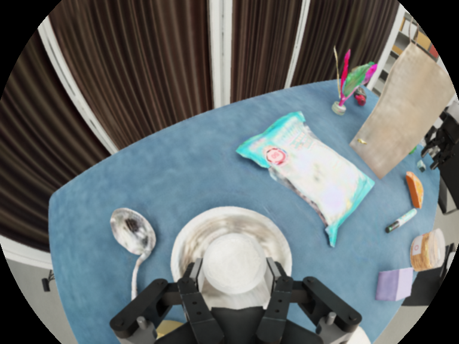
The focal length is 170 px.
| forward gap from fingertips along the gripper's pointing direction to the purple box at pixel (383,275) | 7 millimetres. |
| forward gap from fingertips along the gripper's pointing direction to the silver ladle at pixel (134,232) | 64 millimetres. |
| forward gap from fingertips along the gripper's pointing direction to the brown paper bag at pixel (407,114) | 8 millimetres. |
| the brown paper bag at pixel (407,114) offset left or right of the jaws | Right by 299 millimetres. |
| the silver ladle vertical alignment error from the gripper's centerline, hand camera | Up by 3 millimetres. |
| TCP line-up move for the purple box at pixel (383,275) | Right by 250 millimetres, down by 79 millimetres. |
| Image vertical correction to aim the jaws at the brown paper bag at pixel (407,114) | Up. |
